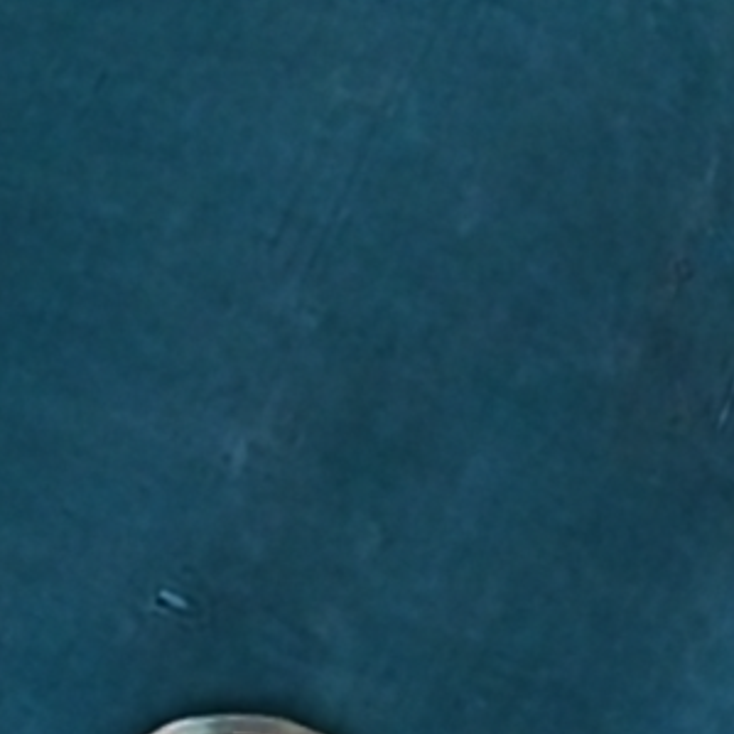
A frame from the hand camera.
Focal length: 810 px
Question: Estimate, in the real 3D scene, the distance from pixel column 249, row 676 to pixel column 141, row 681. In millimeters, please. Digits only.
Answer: 35

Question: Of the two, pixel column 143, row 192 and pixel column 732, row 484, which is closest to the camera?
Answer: pixel column 143, row 192

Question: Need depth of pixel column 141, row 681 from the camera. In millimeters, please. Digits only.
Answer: 239

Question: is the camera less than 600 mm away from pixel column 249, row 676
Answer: yes

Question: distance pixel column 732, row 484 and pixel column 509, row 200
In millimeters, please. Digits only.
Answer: 129

